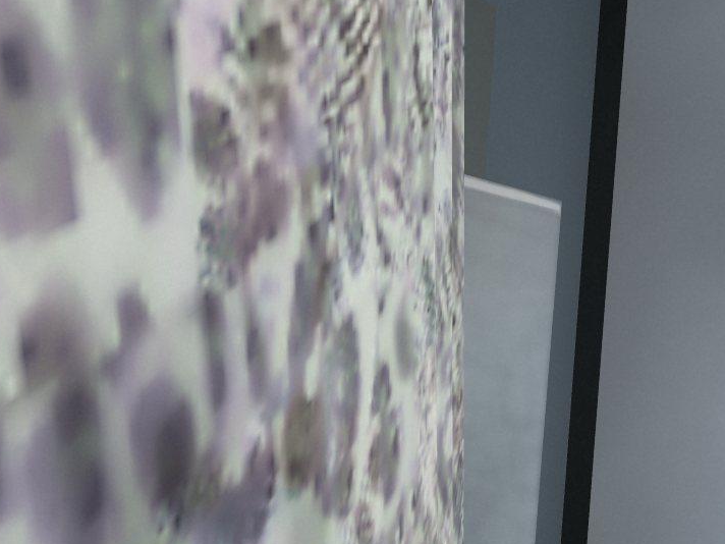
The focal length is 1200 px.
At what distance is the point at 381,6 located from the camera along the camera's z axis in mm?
159

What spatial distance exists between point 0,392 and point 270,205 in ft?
0.158

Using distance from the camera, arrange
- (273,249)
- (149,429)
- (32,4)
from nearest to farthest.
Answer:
(32,4) → (149,429) → (273,249)

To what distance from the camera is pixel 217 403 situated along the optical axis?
12.1 cm

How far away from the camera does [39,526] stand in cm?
9.3

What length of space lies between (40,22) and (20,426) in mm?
30

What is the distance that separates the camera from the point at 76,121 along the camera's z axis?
9.4cm

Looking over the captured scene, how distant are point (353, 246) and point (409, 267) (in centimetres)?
2.6

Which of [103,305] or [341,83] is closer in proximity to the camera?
[103,305]

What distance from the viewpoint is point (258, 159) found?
4.94 inches

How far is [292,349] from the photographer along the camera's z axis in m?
0.139

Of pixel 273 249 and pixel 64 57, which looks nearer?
pixel 64 57

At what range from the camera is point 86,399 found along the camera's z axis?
3.86 inches

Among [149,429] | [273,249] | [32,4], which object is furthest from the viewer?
[273,249]

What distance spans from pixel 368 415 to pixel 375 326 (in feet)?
0.041

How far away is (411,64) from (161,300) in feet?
0.254

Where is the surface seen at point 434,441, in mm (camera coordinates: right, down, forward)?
(12, 29, 202)

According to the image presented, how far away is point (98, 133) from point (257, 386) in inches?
1.66

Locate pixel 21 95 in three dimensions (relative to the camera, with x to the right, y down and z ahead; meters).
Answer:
(-0.025, -0.013, 0.087)

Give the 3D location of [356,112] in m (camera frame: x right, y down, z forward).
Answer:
(-0.001, -0.020, 0.153)

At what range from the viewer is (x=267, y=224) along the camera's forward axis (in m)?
0.129

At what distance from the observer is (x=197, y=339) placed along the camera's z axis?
0.116 m

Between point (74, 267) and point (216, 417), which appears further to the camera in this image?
point (216, 417)
